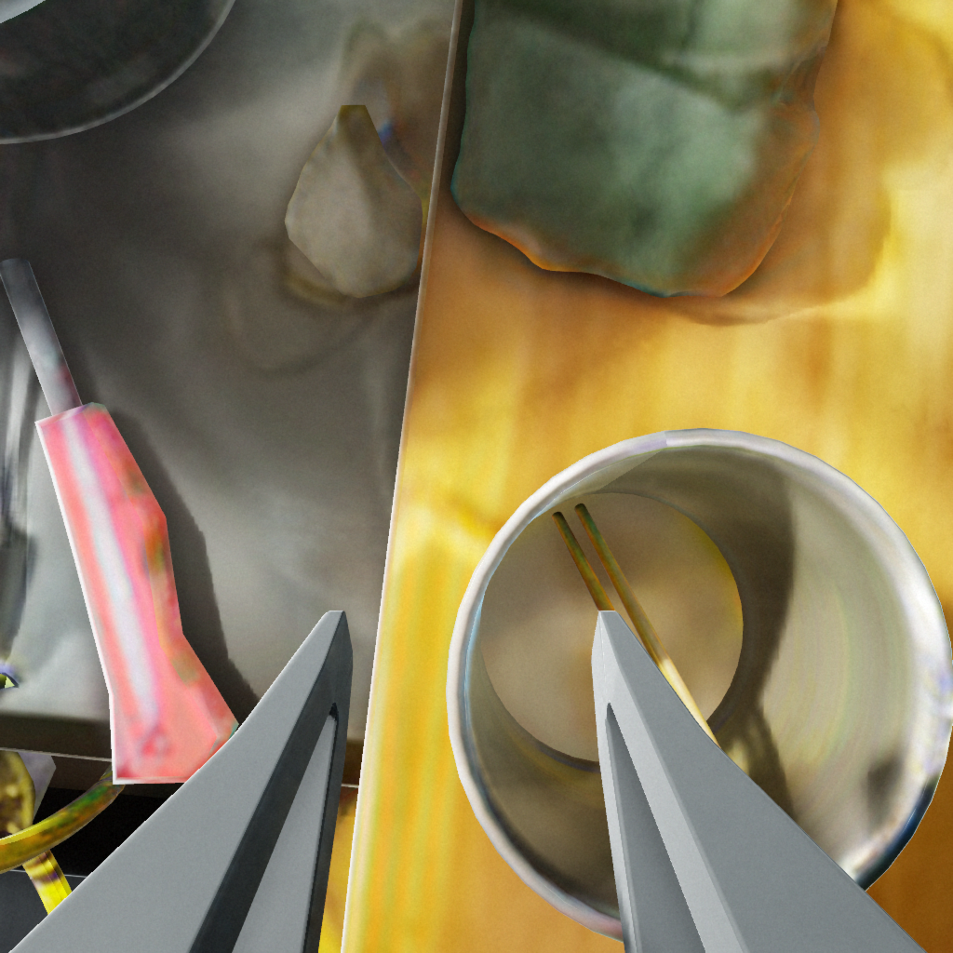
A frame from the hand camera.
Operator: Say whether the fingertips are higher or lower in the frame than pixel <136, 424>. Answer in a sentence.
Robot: The fingertips are lower in the frame.
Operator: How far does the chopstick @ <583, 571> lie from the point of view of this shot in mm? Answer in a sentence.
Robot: It's 230 millimeters away.
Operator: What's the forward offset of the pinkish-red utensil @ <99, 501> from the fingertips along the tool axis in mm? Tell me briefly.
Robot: Approx. 137 millimeters.
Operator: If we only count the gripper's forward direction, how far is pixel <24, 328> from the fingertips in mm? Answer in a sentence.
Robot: It's 189 millimeters.
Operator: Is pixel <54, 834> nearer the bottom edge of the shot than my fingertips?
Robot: Yes.
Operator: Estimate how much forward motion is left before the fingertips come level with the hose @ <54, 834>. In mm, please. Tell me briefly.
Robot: 102 millimeters forward.
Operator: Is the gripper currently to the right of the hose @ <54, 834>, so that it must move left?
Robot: yes
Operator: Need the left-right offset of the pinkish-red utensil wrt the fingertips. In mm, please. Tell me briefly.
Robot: 154 millimeters left, roughly.
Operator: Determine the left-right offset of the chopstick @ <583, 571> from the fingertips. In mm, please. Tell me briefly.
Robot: About 36 millimeters right, I think.
